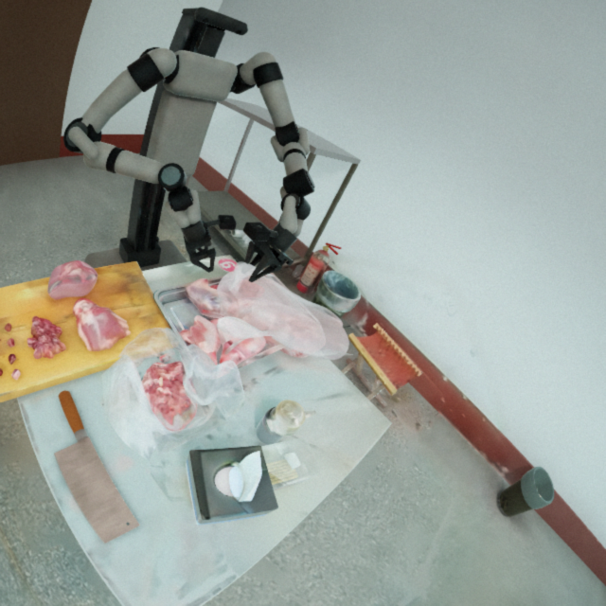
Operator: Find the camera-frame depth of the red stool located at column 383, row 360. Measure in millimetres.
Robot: 1303 mm.
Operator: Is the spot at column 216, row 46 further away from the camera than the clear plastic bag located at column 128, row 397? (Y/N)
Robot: Y.
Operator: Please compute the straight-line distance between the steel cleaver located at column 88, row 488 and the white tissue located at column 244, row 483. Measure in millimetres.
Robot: 299 mm.
